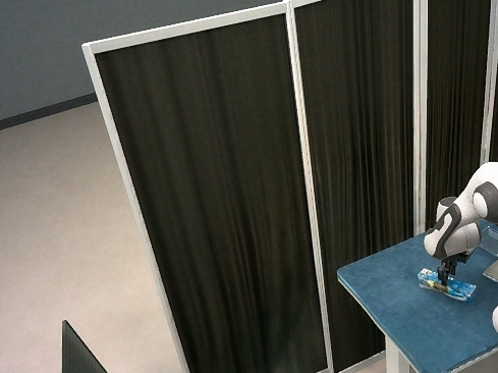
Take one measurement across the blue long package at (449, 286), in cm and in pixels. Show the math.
Actual size ~ 21.2 cm
Edge pixels: (417, 275), (475, 296)
Size in the image = sqrt((475 - 417)**2 + (296 - 275)**2) = 62 px
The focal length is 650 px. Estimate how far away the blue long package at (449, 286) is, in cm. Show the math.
Distance from the camera = focal length * actual size / size in the image = 650 * 21.2 / 62 = 222.3 cm
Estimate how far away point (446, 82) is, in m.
2.462
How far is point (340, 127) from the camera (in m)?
2.241
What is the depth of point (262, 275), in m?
2.387
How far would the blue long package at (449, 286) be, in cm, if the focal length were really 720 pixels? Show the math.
Distance from the camera = focal length * actual size / size in the image = 720 * 21.2 / 62 = 246.2 cm
